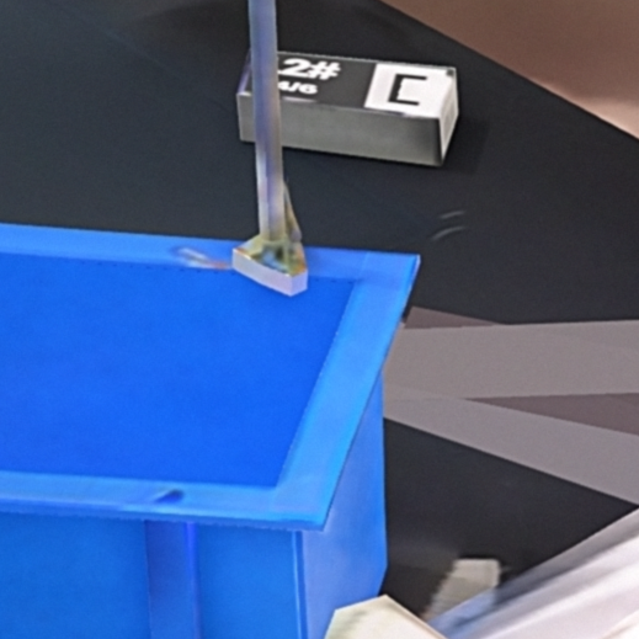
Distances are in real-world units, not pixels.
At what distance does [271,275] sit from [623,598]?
0.382ft

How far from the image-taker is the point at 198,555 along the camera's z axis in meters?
1.248

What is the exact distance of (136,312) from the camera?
1337 millimetres

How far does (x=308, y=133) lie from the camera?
5.067 feet

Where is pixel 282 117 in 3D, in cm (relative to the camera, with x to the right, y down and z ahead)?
(-1.0, -5.6, 154.4)

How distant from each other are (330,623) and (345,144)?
28.6 centimetres

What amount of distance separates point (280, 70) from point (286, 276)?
250 mm

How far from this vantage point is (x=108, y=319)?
133.9 centimetres

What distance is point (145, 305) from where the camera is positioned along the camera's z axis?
133.5 centimetres

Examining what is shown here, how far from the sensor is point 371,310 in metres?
1.308

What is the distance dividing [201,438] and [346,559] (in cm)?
6.7

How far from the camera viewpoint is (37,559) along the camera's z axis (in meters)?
1.256

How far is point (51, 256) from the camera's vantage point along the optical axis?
1.334 metres

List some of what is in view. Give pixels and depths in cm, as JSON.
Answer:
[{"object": "small box", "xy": [395, 101], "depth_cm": 153.9}, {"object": "thin upright rod", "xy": [269, 188], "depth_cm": 132.1}]

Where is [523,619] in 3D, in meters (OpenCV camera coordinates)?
(0.049, 0.072, 1.325)

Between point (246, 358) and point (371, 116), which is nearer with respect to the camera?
point (246, 358)
